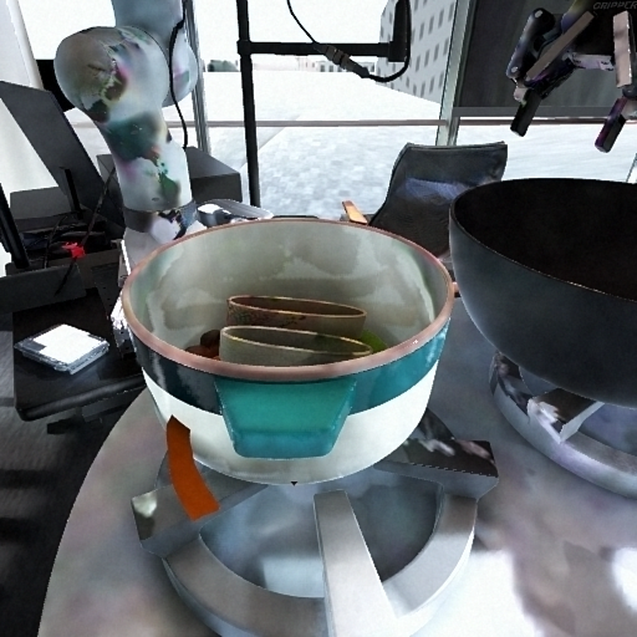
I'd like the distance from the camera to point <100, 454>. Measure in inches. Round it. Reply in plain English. Roughly 8 in from the viewpoint.
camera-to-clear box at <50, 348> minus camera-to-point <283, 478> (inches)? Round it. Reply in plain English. 21 in, approximately.
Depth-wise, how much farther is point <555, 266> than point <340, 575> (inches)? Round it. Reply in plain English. Roughly 6 in.
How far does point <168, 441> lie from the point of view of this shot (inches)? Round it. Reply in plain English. Roughly 6 in.
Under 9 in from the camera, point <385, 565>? yes
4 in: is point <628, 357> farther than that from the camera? yes
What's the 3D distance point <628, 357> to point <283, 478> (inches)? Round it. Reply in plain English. Somewhere around 5 in.
